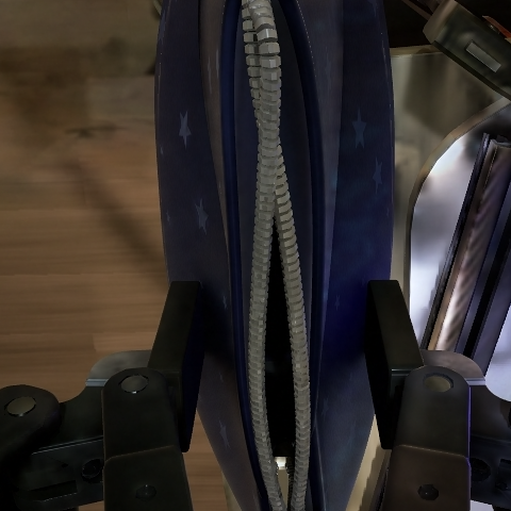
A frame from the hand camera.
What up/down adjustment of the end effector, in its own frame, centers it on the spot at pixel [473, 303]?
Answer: 3.2 in down
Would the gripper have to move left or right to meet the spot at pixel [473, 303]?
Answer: right
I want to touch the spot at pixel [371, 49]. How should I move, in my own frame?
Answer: 0.8 in right, 2.4 in up, 0.7 in forward
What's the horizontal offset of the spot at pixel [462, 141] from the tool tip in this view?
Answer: 3.2 in right
